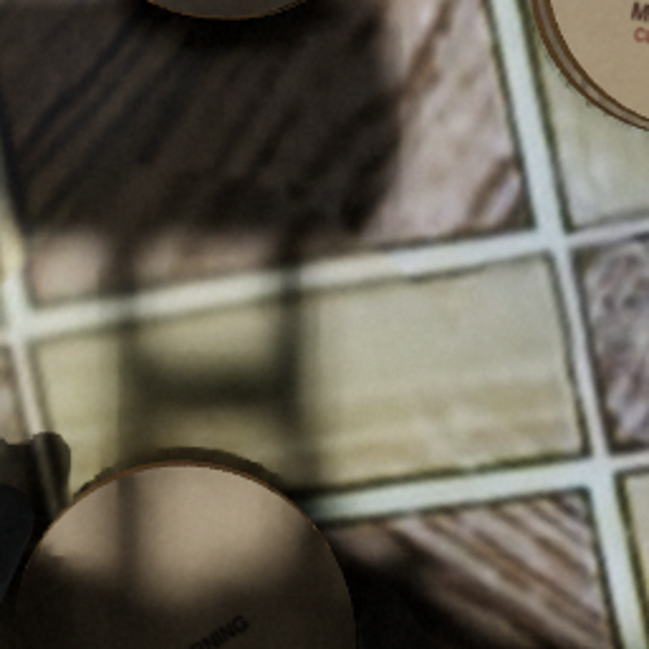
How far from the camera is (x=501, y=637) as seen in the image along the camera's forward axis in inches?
5.30

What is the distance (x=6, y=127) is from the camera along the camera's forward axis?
0.085 metres

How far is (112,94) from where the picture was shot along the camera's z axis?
88 mm

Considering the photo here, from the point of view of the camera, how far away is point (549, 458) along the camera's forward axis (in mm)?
128

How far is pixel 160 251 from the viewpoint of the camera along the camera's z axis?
3.89 inches

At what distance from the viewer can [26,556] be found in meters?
0.108

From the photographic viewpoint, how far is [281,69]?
95 mm

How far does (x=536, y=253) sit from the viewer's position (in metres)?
0.117
